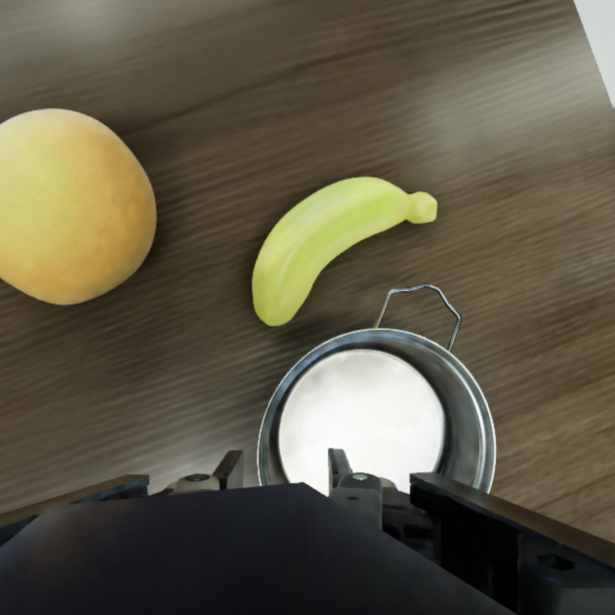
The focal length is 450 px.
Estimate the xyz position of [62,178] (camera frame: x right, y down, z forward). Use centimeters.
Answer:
(-7.5, -4.0, 13.9)

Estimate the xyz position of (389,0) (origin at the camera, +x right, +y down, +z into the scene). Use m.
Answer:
(0.041, -0.154, 0.226)

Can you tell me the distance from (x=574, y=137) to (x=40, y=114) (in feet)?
0.805

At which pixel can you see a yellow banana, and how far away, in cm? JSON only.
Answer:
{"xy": [289, 286], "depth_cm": 18.5}

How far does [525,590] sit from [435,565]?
0.044 metres

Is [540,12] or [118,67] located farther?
[540,12]

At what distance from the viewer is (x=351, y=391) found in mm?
212

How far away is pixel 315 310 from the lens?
212 mm

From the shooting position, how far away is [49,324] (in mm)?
195

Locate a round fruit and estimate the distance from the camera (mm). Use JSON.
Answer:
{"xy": [62, 202], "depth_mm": 139}

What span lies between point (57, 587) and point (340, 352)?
18.5 cm

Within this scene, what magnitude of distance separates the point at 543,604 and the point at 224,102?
214 millimetres

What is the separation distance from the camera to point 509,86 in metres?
0.233

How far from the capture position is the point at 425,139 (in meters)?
0.225

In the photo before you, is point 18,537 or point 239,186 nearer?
point 18,537

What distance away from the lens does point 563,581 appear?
2.81 inches

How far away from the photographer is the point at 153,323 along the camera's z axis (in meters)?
0.201

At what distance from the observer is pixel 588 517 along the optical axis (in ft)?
0.744

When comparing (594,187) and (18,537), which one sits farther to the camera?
(594,187)
